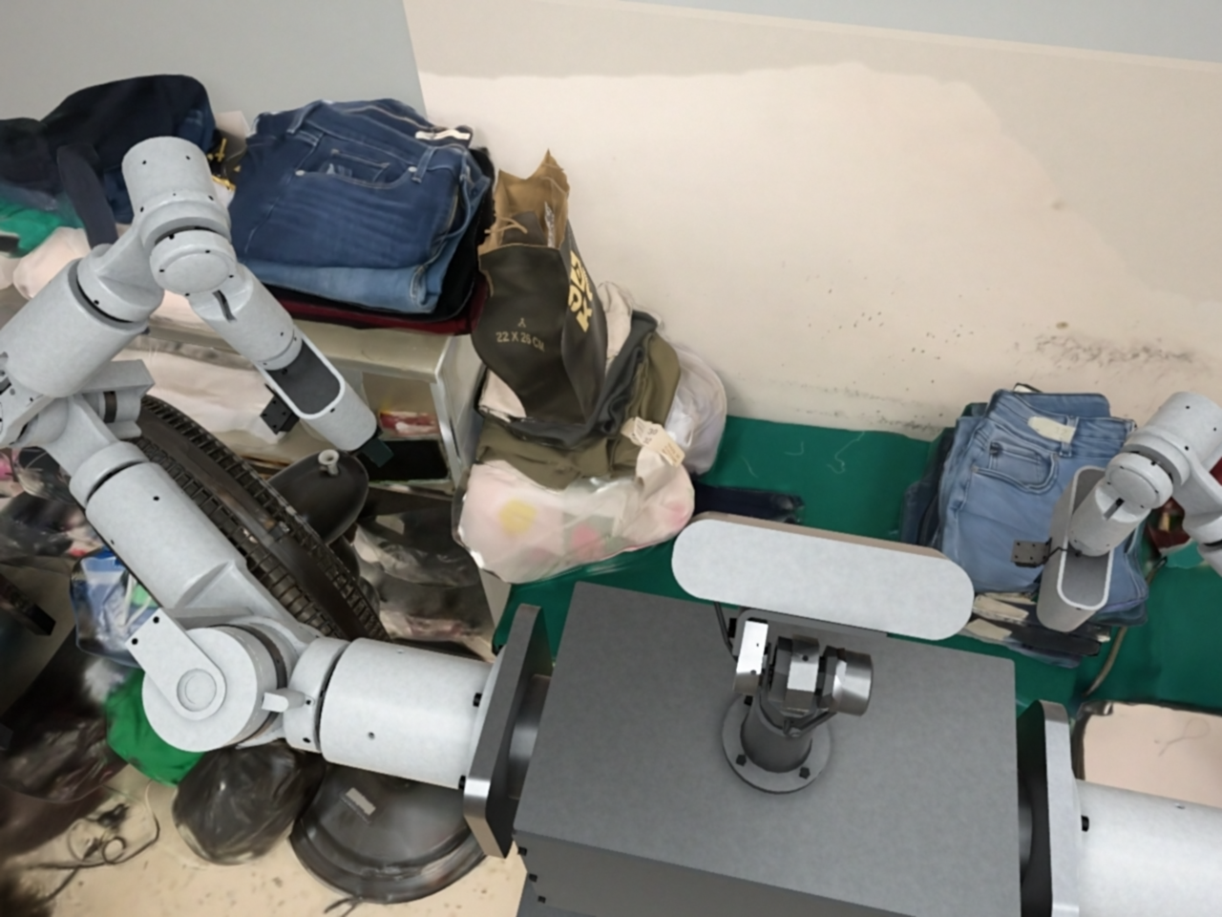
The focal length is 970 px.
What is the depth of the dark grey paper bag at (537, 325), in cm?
125.3
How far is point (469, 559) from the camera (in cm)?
165.0
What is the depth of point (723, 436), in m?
1.508
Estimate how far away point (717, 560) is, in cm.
51.1
